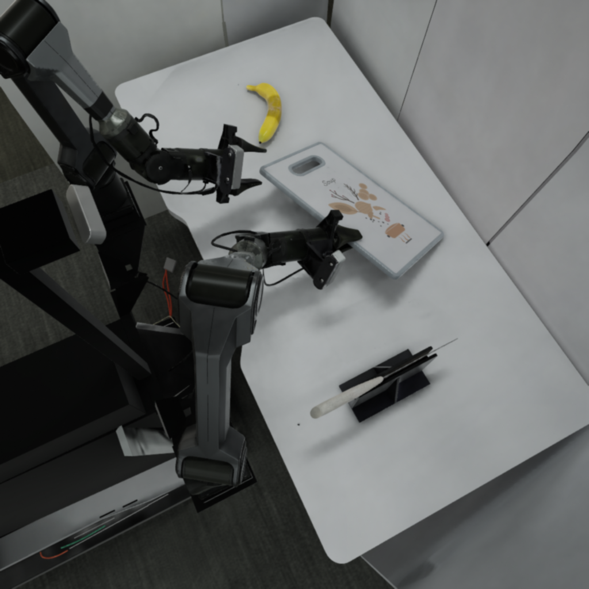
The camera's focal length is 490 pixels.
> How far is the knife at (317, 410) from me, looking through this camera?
Maybe 78.3 cm.
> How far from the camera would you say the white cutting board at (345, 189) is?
About 105.4 cm.
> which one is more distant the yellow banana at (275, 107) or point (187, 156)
My answer is the yellow banana at (275, 107).
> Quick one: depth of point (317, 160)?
Its depth is about 110.4 cm.
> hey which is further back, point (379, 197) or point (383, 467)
Point (379, 197) is deeper.
